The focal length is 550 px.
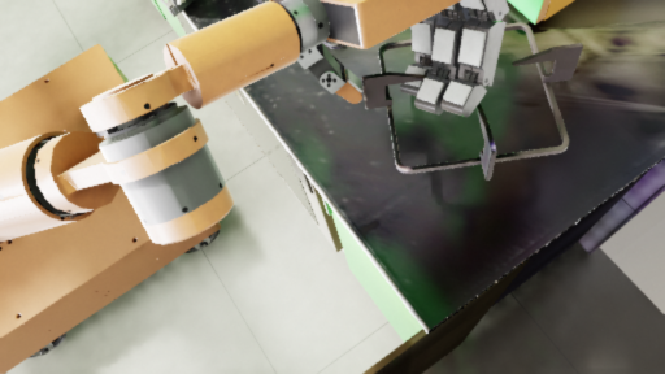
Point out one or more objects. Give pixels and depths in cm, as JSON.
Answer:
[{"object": "pan support", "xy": [568, 57], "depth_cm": 57.2}]

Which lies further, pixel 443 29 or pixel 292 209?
pixel 292 209

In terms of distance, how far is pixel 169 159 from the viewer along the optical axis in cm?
35.3

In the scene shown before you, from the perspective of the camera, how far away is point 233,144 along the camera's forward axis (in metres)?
1.65

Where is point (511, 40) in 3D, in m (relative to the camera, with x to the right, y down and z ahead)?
(0.233, -0.191, 0.713)

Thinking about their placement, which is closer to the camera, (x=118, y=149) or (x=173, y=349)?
(x=118, y=149)

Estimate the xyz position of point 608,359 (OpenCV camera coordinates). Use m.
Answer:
(0.657, 0.410, 1.299)

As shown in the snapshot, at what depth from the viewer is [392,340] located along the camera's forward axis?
4.495ft

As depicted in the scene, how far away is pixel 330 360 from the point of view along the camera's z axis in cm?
136.8

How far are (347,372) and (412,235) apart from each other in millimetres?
834

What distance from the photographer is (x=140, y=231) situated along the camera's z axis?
3.997ft

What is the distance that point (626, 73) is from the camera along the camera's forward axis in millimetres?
675

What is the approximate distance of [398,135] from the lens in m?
0.68

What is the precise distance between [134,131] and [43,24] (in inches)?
73.73

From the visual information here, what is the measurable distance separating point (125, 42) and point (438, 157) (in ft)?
4.99

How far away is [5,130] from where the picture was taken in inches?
53.92

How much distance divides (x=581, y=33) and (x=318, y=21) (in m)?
0.44

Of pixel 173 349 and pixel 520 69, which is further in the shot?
pixel 173 349
